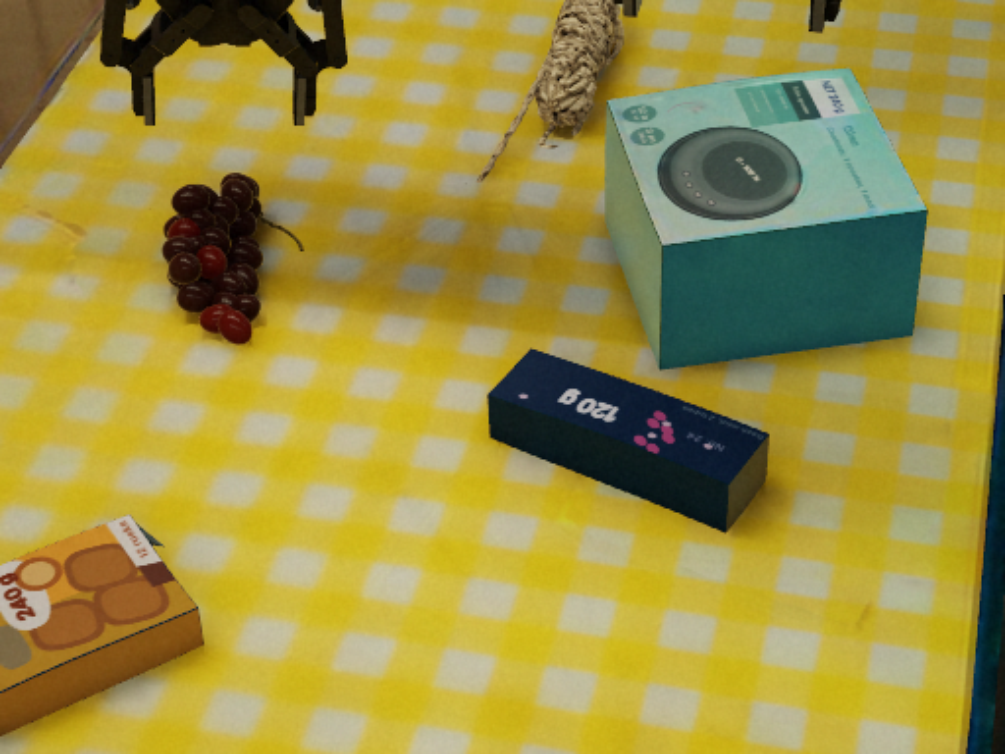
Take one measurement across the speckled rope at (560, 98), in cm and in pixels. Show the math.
Real size ≈ 4.5 cm
Edge pixels: (532, 85), (588, 112)
Apparent size = √((588 - 532)² + (112 - 85)²) = 62 px
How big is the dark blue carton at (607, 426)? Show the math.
Real size ≈ 16.5 cm
Edge pixels: (498, 383), (760, 488)
Apparent size = √((760 - 498)² + (488 - 383)²) = 282 px
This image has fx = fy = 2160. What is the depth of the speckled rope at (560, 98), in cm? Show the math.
Depth = focal length · real size / apparent size = 2160 · 4.5 / 62 = 156.8 cm
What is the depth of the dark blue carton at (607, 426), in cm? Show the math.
Depth = focal length · real size / apparent size = 2160 · 16.5 / 282 = 126.4 cm
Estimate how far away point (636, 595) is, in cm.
117.9
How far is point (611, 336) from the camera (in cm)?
135.1
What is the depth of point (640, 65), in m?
1.60
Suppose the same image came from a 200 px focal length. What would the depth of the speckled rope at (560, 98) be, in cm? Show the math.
Depth = focal length · real size / apparent size = 200 · 4.5 / 62 = 14.5 cm
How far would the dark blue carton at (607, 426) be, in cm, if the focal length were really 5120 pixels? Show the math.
Depth = focal length · real size / apparent size = 5120 · 16.5 / 282 = 299.6 cm
